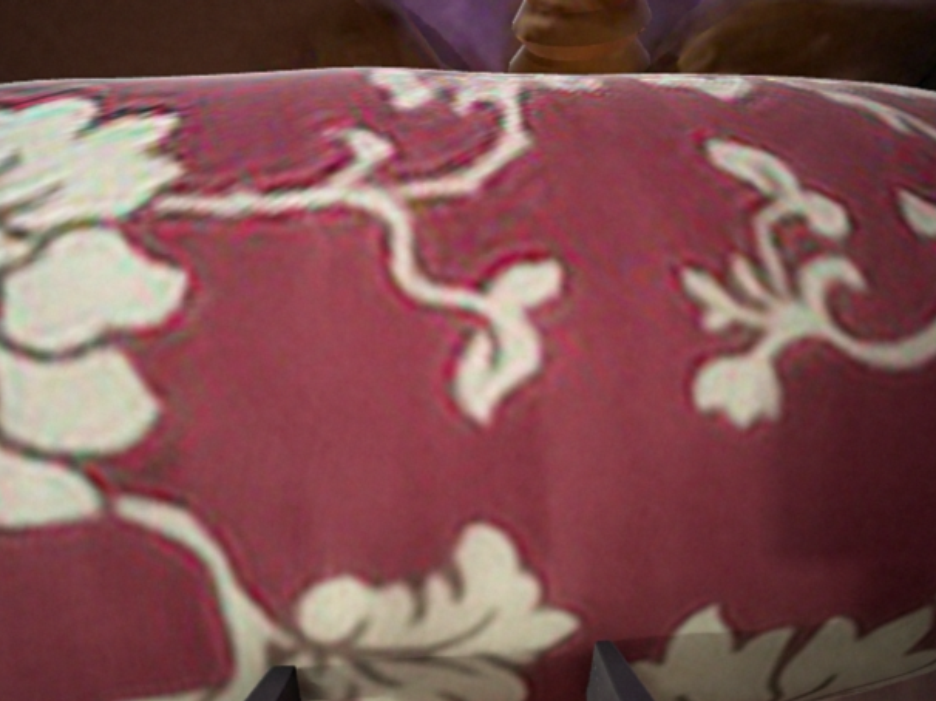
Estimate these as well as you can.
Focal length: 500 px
Question: Give me the in-plane correction for aiming the gripper at the spot at (23, 138). Answer in mm. Digits only. Count right and up as positive.
Answer: (-96, +105)

Question: How far in the gripper's pointing direction does the spot at (935, 653) lie beyond the fingertips, in mm? Digits only.
Answer: 7

Question: Is the gripper to the left of the spot at (348, 62) in the image?
Answer: no

Question: How far forward is the spot at (23, 138), measured from the fingertips along where the gripper points, in mm? Digits only.
Answer: 49

